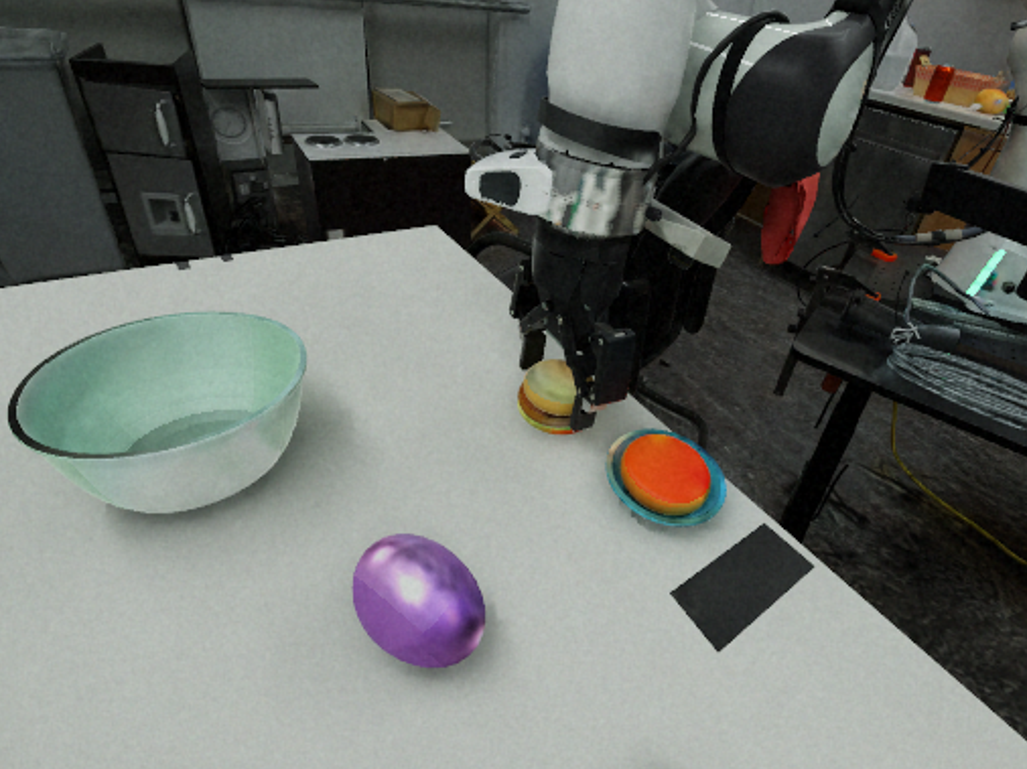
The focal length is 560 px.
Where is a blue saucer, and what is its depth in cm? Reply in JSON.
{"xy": [620, 490], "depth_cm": 42.7}
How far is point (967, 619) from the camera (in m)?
1.294
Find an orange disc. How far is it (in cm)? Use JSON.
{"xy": [685, 479], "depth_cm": 43.6}
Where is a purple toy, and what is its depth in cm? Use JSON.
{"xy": [433, 613], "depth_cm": 29.3}
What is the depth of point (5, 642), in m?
0.305
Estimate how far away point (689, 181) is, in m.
0.882
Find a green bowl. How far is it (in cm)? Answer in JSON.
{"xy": [173, 437], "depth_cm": 43.3}
